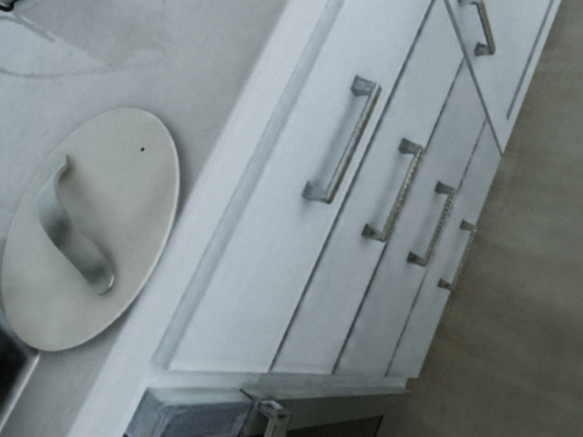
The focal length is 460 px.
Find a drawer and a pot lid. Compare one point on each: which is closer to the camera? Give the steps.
Drawer: at (408, 363), depth ≈ 90.6 cm
Pot lid: at (98, 224), depth ≈ 36.1 cm
Comparison: 36.1 < 90.6
Closer: pot lid
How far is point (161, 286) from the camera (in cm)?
34.0
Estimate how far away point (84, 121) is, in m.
0.453
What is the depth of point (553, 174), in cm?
112.0
